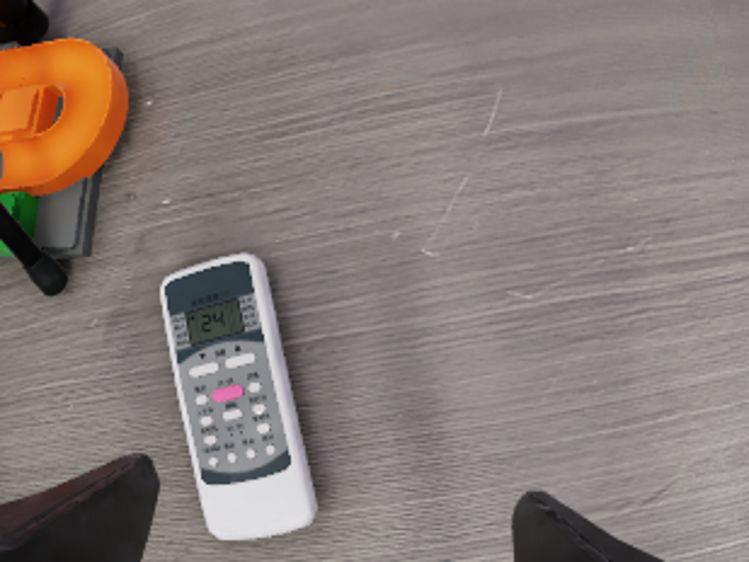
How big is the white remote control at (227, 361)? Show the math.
True size ≈ 13.4 cm
Opposite edges: (206, 261), (266, 537)
Size in the image = √((266 - 206)² + (537 - 261)²) = 282 px
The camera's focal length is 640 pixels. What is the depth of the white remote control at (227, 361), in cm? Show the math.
Distance from the camera = focal length × true size / size in the image = 640 × 13.4 / 282 = 30.4 cm
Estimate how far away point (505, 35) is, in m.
0.315
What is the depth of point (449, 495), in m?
0.292
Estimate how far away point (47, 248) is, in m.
0.320
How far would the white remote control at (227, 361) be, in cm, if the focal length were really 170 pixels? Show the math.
Distance from the camera = focal length × true size / size in the image = 170 × 13.4 / 282 = 8.1 cm
